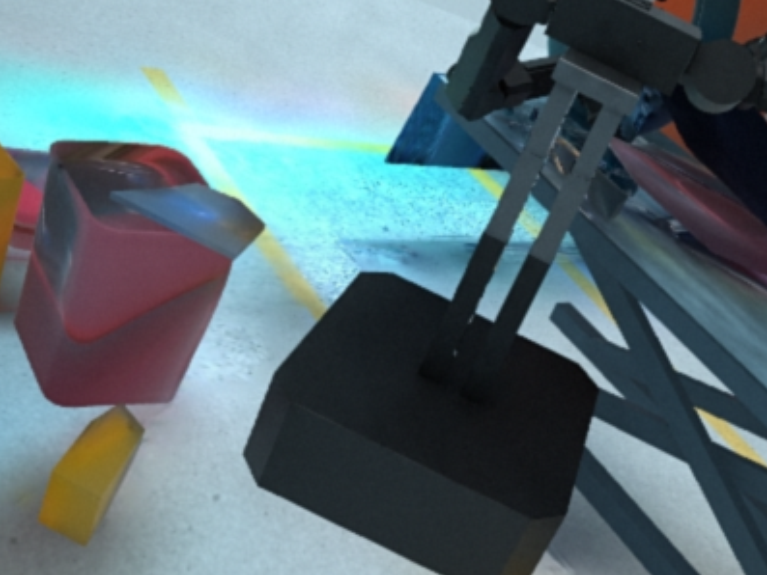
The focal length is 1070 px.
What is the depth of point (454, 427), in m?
2.066
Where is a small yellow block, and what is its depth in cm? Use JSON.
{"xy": [76, 475], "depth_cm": 175.8}
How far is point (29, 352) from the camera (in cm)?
210.6
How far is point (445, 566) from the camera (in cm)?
200.3
